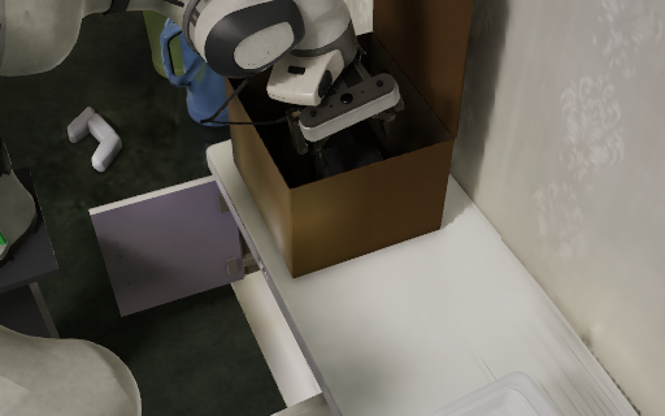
From where this photo was taken, how far away is the white angular block near <111, 144>?
[A] 135.5 centimetres
[B] 471.7 centimetres
[C] 311.2 centimetres
[D] 205.4 centimetres
=> [D] 205.4 centimetres
How far away does the cabinet door near <204, 235> sit from the point where this was shot?
[A] 296.4 centimetres
[B] 152.1 centimetres
=> [B] 152.1 centimetres
Depth estimate for point <233, 60>, please.
[A] 21.6 centimetres
[B] 90.9 centimetres
[C] 44.3 centimetres
[D] 186.5 centimetres
=> [B] 90.9 centimetres
Please compute the straight-line distance between the cabinet door near <204, 235> and the white angular block near <111, 144>.
[A] 64.3 centimetres
[B] 96.7 centimetres
[C] 28.5 centimetres
[D] 42.8 centimetres
=> [A] 64.3 centimetres
How much extra distance from the camera does point <64, 306> have compared with point <442, 386>?
[A] 129.4 centimetres
[B] 33.0 centimetres
[C] 16.6 centimetres
[D] 65.3 centimetres
=> [D] 65.3 centimetres
depth of point <476, 181>
[A] 131.7 centimetres
[B] 69.4 centimetres
[C] 36.6 centimetres
=> [A] 131.7 centimetres
How far away from the viewer does point <363, 367> sit?
[A] 68.5 centimetres
[B] 192.5 centimetres
[C] 114.8 centimetres
=> [C] 114.8 centimetres
